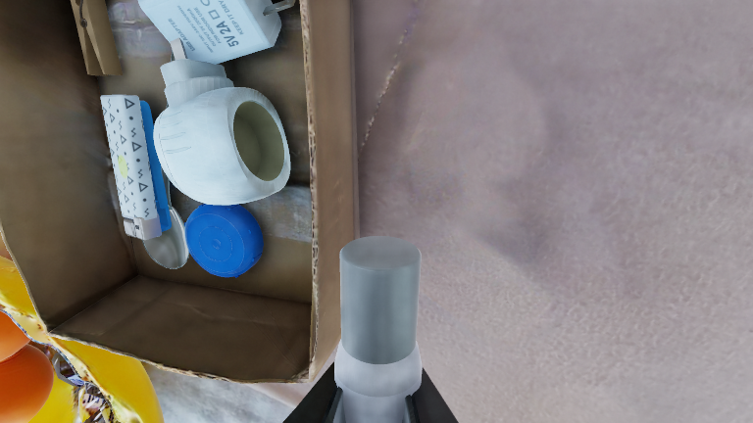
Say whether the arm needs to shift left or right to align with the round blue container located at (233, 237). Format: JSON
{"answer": "left"}

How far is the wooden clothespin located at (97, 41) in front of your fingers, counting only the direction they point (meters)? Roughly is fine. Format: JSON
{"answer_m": 0.14}

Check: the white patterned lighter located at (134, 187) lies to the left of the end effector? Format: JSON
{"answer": true}

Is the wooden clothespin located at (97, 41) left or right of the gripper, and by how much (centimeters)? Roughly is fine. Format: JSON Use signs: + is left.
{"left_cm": 16}

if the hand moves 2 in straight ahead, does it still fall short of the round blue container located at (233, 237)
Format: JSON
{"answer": true}

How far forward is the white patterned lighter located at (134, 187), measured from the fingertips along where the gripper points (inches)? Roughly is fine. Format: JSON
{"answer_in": 5}

